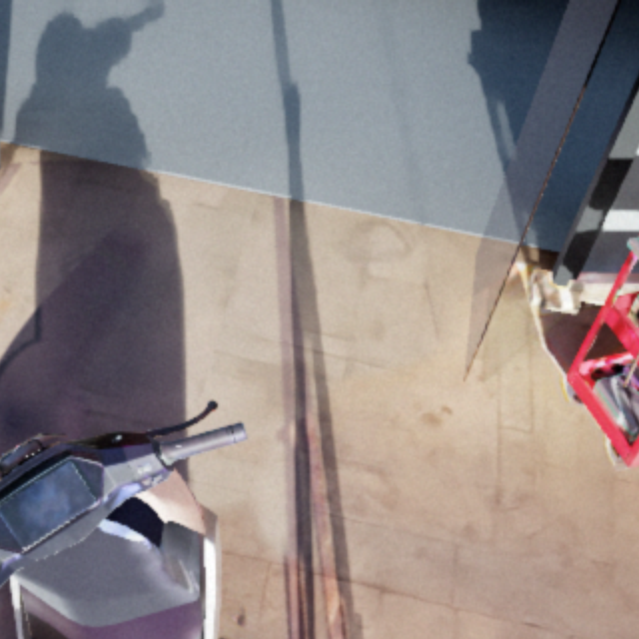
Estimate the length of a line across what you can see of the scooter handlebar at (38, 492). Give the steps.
Real size ≈ 17.7 cm
Edge pixels: (20, 464), (72, 545)
Size in pixels = √((72 − 20)² + (545 − 464)²) = 96 px
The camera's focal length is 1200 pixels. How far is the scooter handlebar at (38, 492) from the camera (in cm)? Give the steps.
Depth = focal length × real size / size in pixels = 1200 × 17.7 / 96 = 221.2 cm
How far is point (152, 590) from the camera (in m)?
2.315
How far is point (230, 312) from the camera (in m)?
3.839
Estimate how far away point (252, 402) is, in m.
3.607
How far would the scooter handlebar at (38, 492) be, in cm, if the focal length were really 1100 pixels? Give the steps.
Depth = focal length × real size / size in pixels = 1100 × 17.7 / 96 = 202.8 cm
